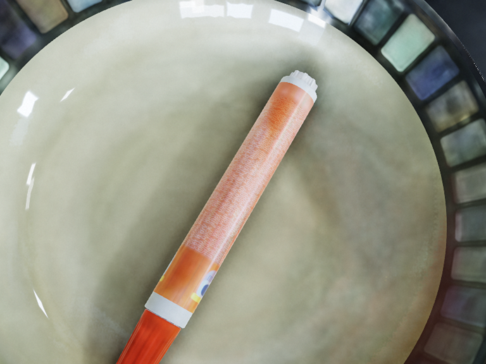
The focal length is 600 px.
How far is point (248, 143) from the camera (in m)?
0.222
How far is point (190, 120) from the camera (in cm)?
24.2
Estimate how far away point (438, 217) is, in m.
0.221
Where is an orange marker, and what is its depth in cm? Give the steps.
Pixel: (186, 285)
Edge pixels: (217, 185), (254, 207)
Span in the image = √((254 - 217)² + (207 - 185)²) = 43 px
Real span ≈ 1.6 cm
Distance = focal length · real span / span in the image = 600 · 1.6 / 43 = 22.3 cm
